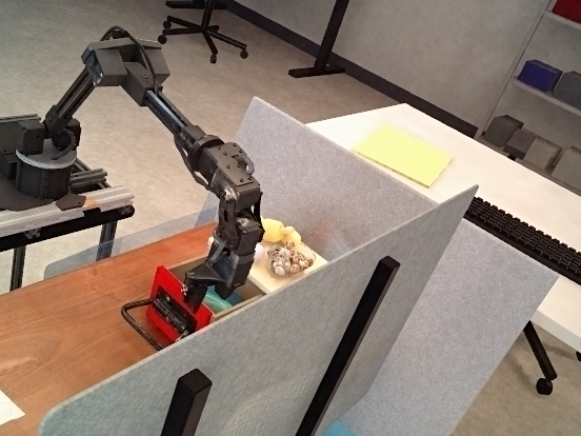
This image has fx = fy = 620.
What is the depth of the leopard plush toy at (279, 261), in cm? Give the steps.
Real size ≈ 5.5 cm
Edges: (268, 266), (301, 253)
Apparent size = √((301 − 268)² + (266 − 253)²) = 35 px
Depth = focal length × real size ÷ apparent size = 620 × 5.5 ÷ 35 = 97.4 cm
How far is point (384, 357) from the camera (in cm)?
101.9
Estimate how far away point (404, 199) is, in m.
1.030
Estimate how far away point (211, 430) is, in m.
0.572
